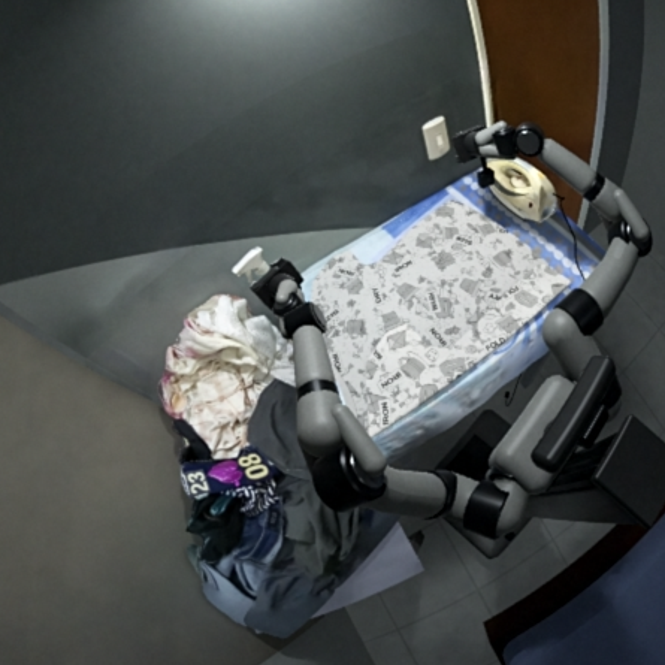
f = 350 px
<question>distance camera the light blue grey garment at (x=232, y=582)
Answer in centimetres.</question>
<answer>69.2 centimeters</answer>
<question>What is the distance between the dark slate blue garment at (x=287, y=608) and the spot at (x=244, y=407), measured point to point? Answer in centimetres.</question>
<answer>54.1 centimeters</answer>
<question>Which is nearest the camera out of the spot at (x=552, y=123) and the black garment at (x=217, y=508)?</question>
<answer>the black garment at (x=217, y=508)</answer>
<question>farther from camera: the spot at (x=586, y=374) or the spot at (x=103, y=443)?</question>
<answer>the spot at (x=103, y=443)</answer>
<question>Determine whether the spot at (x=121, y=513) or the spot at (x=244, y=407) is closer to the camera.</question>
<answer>the spot at (x=121, y=513)</answer>
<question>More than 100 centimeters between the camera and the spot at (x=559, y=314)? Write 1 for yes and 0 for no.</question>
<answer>0</answer>
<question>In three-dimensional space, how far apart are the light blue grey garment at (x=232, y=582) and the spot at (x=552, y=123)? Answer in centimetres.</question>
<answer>176.5 centimeters</answer>
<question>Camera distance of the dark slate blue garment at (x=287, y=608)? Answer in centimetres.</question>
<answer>66.9 centimeters</answer>
